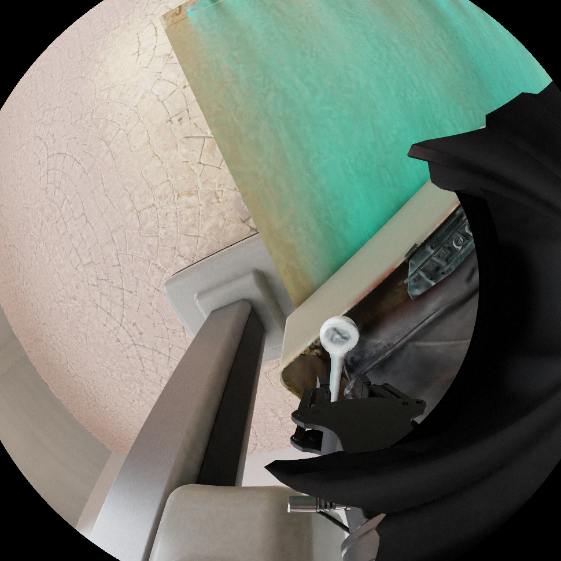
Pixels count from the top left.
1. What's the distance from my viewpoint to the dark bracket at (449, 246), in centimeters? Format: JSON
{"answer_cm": 14.9}
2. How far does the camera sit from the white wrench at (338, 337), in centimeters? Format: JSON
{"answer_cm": 18.7}
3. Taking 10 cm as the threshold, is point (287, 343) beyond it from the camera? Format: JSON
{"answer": true}
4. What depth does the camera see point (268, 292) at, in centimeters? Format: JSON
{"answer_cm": 77.3}
